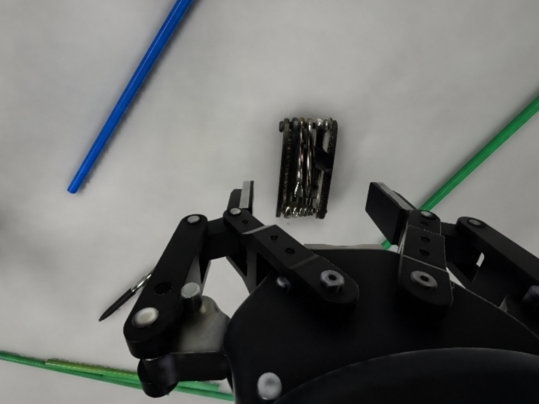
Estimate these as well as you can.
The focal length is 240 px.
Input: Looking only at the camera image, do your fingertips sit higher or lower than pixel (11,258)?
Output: Higher.
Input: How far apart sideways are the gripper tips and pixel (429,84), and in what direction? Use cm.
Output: Right: 10.6 centimetres.
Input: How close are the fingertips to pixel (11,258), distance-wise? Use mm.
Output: Approximately 343 millimetres.
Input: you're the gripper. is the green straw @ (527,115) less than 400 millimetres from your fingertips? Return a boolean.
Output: True
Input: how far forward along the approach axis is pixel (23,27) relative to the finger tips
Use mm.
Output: Approximately 67 millimetres.
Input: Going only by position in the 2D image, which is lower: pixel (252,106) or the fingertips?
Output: The fingertips.
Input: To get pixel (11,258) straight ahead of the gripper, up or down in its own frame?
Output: Down.
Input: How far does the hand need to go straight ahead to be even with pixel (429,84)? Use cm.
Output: Approximately 6.1 centimetres.
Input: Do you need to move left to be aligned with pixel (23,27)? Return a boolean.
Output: True
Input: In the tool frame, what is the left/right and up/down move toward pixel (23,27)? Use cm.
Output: Left: 21.3 centimetres / up: 10.5 centimetres.
